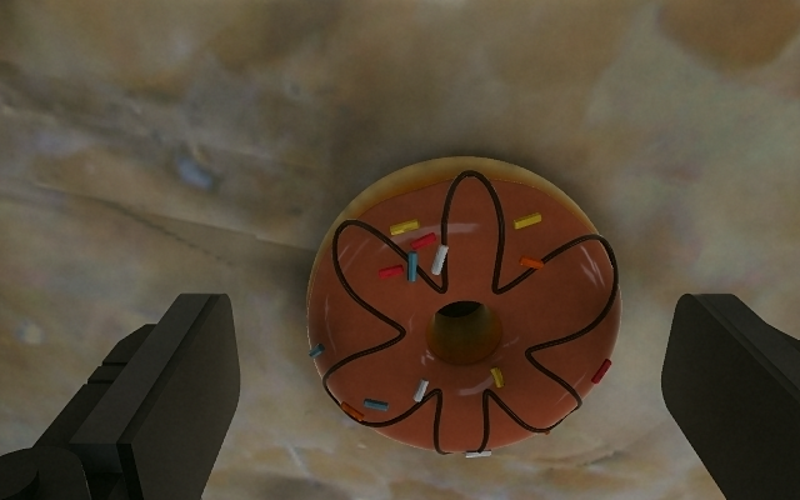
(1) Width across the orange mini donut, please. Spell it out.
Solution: fifty-two millimetres
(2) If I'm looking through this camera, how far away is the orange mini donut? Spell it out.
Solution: ninety-nine millimetres
